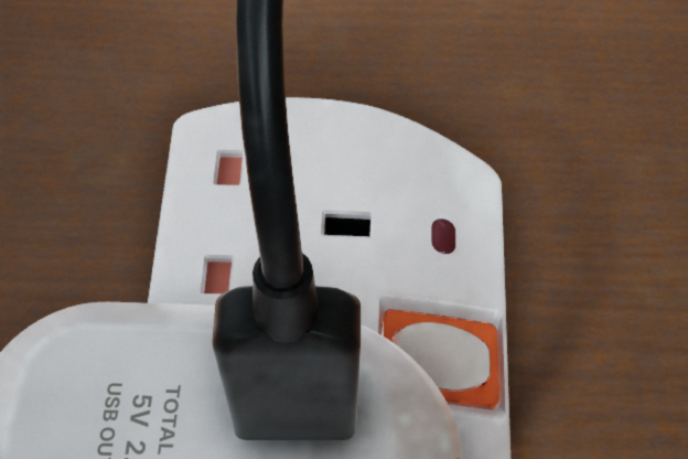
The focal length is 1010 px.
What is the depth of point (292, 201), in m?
0.088
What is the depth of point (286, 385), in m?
0.111
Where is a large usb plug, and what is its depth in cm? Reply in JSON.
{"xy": [309, 393], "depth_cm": 11.3}
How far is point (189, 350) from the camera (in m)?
0.133
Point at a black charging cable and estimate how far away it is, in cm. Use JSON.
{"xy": [265, 149], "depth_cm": 8.5}
